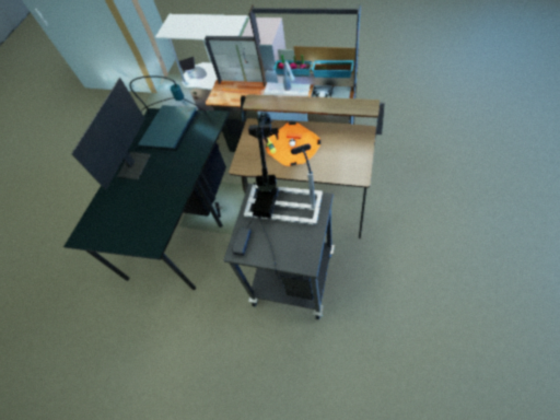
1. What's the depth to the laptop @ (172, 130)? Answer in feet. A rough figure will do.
8
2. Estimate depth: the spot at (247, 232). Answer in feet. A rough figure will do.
6
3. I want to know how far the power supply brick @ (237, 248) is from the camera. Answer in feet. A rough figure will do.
6
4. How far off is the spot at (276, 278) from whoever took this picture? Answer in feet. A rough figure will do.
8
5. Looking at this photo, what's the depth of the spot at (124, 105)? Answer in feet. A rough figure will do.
7
